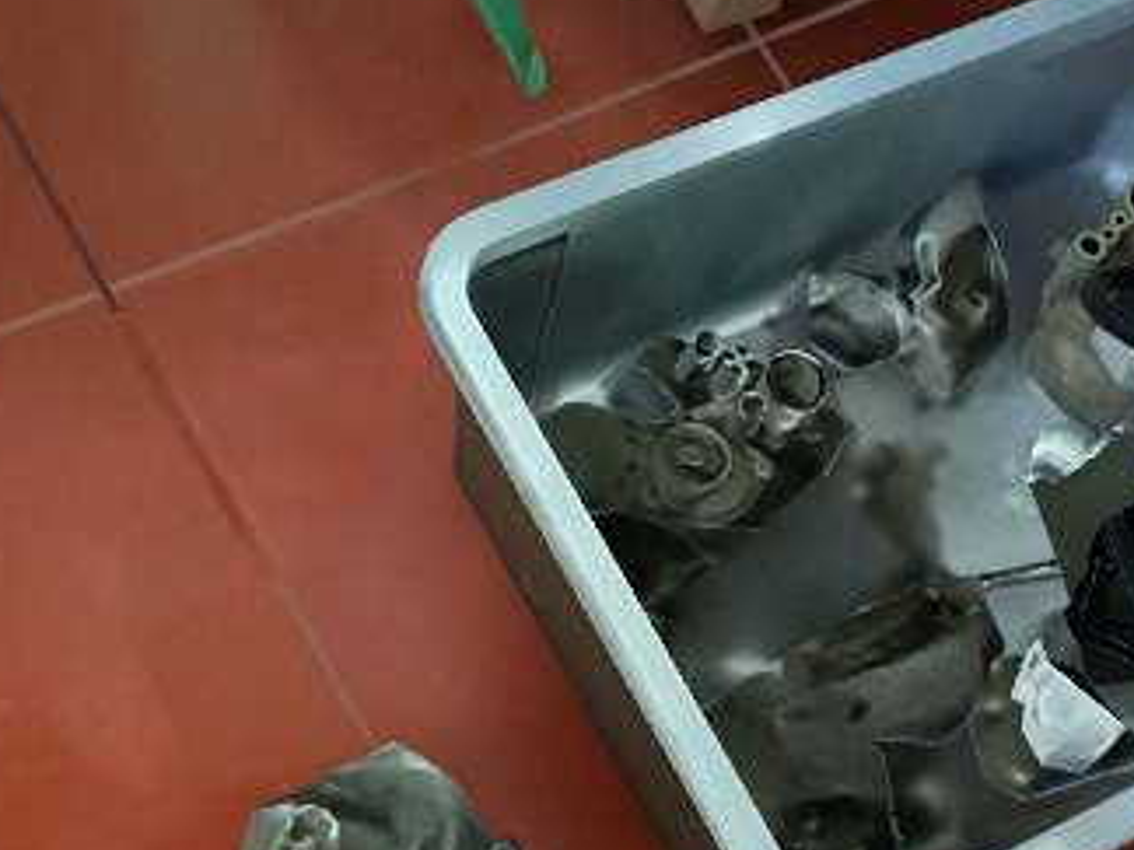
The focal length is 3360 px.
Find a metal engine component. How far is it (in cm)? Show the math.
Position in the image: (908, 285)
Endpoints: (837, 365), (1000, 259)
Size in pixels = √((1000 − 837)² + (365 − 259)²) = 194 px
Actual size ≈ 8.1 cm
Distance from the camera = focal length × actual size / size in pixels = 3360 × 8.1 / 194 = 140.3 cm
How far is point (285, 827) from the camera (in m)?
1.15
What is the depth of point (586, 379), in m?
1.32
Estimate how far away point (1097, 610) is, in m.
1.29
